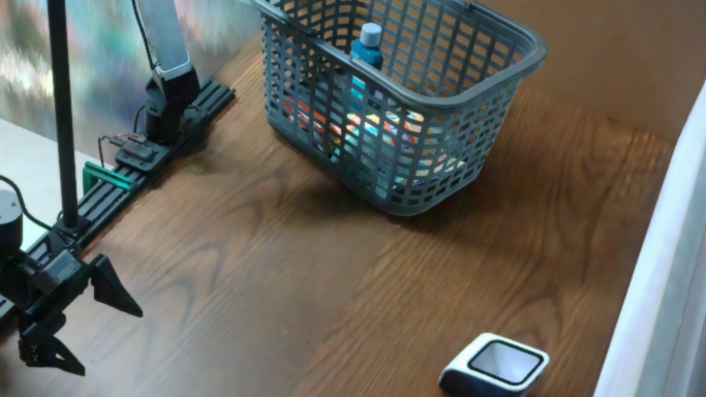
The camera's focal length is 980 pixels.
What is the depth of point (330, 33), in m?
2.03
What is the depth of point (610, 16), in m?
1.76
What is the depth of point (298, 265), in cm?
149.9
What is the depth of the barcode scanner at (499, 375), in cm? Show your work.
Real size ≈ 9.9 cm
Edges: (464, 349), (525, 394)
Size in the image = √((525 - 464)² + (394 - 349)²) = 76 px
Distance = focal length · real size / size in the image = 980 · 9.9 / 76 = 127.7 cm
